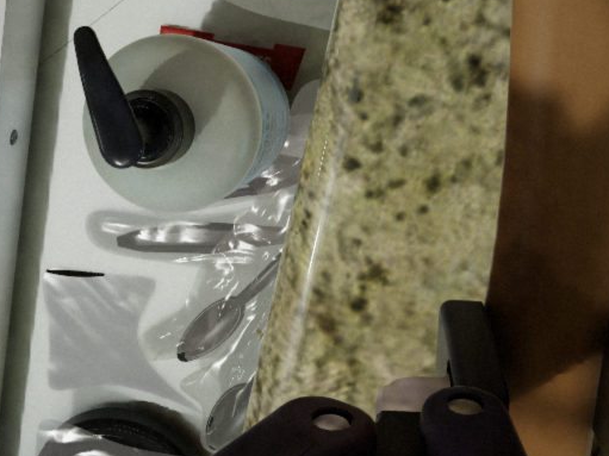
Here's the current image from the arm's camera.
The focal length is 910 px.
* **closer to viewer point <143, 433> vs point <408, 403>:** Point <408, 403>
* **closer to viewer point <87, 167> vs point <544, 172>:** Point <544, 172>
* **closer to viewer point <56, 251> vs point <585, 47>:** Point <585, 47>
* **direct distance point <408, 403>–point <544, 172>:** 5 centimeters
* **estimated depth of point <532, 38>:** 14 centimeters
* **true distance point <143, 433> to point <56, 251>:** 11 centimeters
